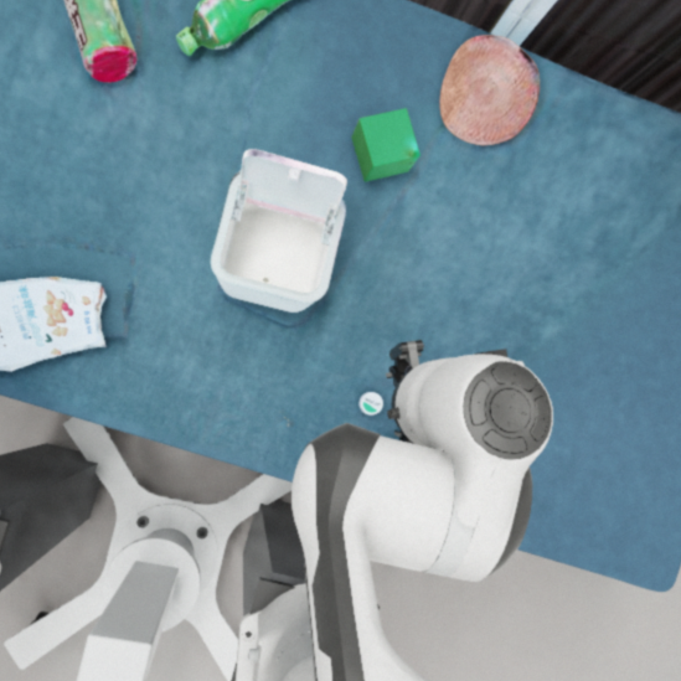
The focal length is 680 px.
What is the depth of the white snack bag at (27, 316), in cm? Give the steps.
True size ≈ 11.0 cm
Edge pixels: (24, 279), (32, 363)
Apparent size = √((32 − 24)² + (363 − 279)²) = 84 px
Distance = focal length × true size ÷ apparent size = 680 × 11.0 ÷ 84 = 89.0 cm
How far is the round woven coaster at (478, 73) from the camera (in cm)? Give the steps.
True size ≈ 14.8 cm
Edge pixels: (445, 76), (535, 106)
Apparent size = √((535 − 445)² + (106 − 76)²) = 95 px
Distance = focal length × true size ÷ apparent size = 680 × 14.8 ÷ 95 = 105.9 cm
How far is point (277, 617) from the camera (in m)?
0.868
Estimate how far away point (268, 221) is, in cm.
96.3
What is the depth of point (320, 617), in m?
0.430
